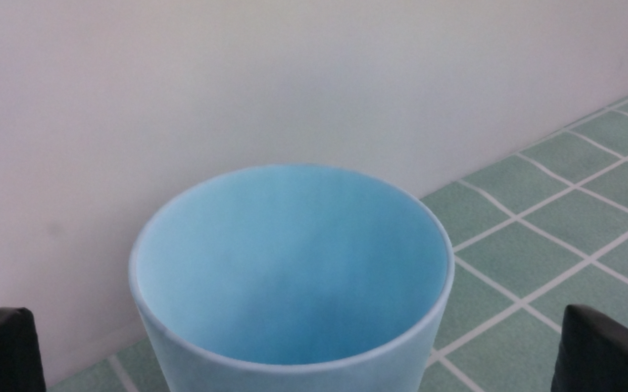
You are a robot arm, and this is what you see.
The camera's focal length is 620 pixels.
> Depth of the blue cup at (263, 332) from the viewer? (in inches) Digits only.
7.8
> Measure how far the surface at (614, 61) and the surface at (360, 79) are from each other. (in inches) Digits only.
8.6
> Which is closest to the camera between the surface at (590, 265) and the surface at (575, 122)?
surface at (590, 265)
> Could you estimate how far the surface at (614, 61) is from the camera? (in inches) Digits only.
15.0
